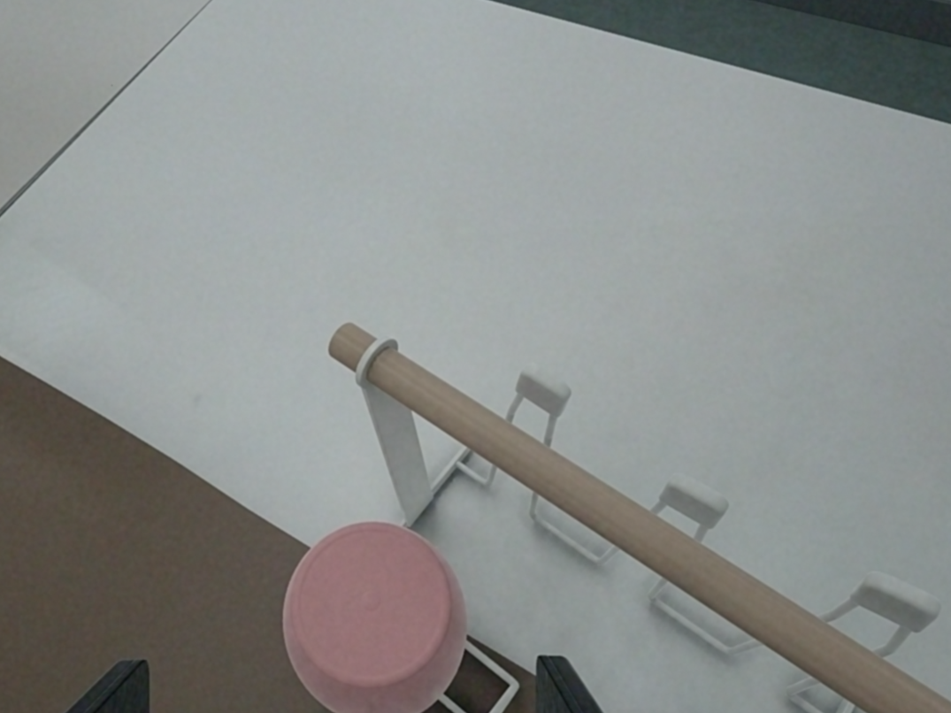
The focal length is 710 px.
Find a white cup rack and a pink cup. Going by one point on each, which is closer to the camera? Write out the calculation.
White cup rack: at (731, 589), depth ~ 20.0 cm
Pink cup: at (368, 655), depth ~ 22.7 cm
Depths: 20.0 < 22.7
Closer to the camera: white cup rack
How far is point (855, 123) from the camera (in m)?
0.513
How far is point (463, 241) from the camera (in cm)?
50.1
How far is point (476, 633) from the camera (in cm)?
37.7
